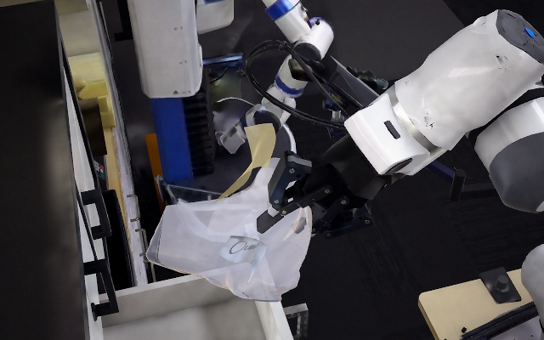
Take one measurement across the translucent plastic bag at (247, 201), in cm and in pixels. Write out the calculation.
Real size: about 19.7 cm
Edge pixels: (215, 285), (275, 133)
Size in pixels = sqrt((275 - 215)^2 + (285 - 133)^2) = 163 px
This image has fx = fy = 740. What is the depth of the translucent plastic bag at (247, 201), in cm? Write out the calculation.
Distance = focal length * real size / size in pixels = 740 * 19.7 / 163 = 89.4 cm
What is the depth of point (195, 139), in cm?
262.5
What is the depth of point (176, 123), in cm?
257.0
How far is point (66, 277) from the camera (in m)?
0.784
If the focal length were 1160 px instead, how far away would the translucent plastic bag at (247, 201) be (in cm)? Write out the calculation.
Distance = focal length * real size / size in pixels = 1160 * 19.7 / 163 = 140.2 cm
